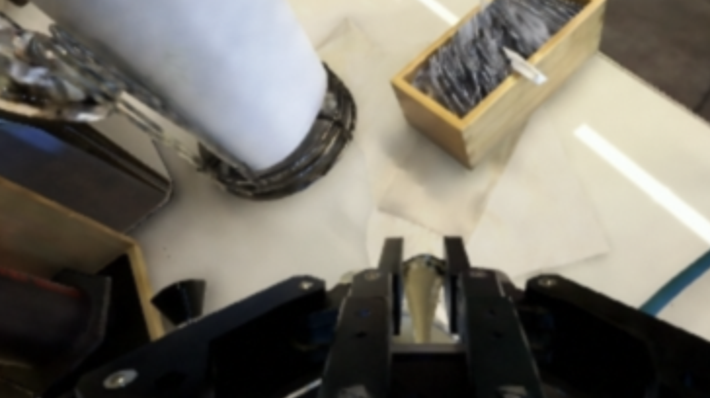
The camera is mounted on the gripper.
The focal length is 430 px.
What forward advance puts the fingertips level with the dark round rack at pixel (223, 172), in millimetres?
239
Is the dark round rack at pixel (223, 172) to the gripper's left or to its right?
left
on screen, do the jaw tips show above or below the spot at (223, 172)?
below
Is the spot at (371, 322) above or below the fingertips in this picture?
below
